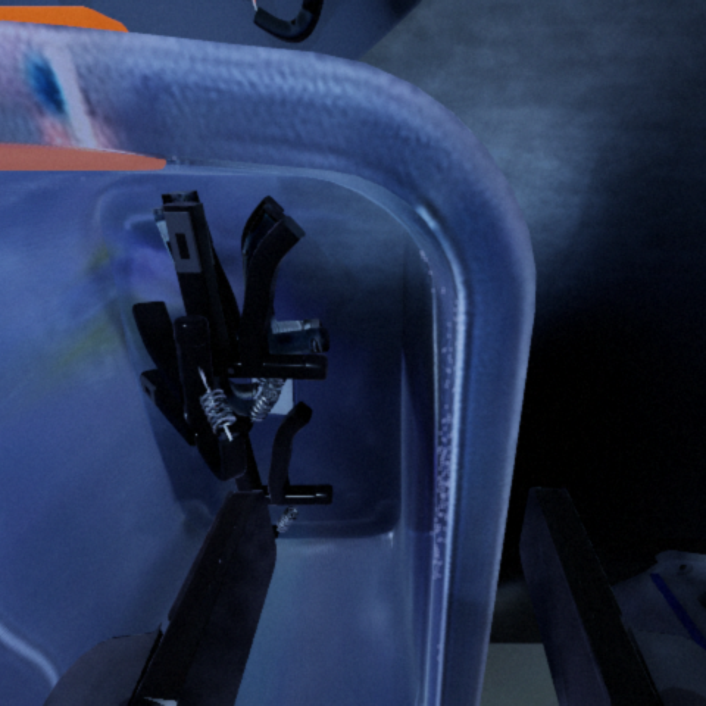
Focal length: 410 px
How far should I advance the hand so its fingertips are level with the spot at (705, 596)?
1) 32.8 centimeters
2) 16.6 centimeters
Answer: 2
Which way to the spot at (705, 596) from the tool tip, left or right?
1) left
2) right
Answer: 2
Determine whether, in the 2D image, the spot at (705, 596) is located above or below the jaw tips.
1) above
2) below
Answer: 2
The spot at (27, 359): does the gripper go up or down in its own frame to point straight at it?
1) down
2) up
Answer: 1
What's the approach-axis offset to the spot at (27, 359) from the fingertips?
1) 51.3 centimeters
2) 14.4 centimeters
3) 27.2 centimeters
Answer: 2
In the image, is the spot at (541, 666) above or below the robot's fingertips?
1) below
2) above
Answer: 1
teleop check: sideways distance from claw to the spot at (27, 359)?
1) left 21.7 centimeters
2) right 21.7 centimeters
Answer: 1
